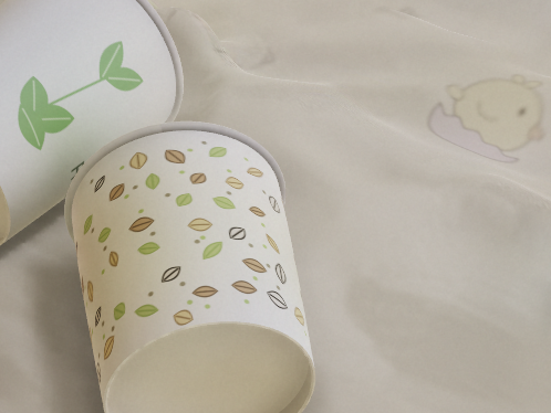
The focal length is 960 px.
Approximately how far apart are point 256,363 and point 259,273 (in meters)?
0.024

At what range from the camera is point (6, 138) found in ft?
0.904

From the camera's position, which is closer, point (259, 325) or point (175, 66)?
point (259, 325)

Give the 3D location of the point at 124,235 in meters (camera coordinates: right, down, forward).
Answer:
(-0.039, 0.008, 0.248)

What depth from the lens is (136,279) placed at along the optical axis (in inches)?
9.32

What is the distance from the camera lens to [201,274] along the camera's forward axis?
0.766 feet

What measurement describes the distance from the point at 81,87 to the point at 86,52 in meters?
0.012

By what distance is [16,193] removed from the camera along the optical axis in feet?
0.916

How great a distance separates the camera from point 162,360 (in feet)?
0.775

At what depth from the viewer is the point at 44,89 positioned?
28.7cm

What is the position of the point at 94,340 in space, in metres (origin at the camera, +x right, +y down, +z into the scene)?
(-0.046, 0.034, 0.244)

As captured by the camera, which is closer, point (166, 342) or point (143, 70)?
point (166, 342)

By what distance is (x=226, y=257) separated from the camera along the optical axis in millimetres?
239

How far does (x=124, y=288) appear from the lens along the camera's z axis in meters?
0.238

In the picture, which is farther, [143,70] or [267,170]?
[143,70]

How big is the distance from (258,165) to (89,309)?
6.4 centimetres

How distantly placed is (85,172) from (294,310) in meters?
0.076
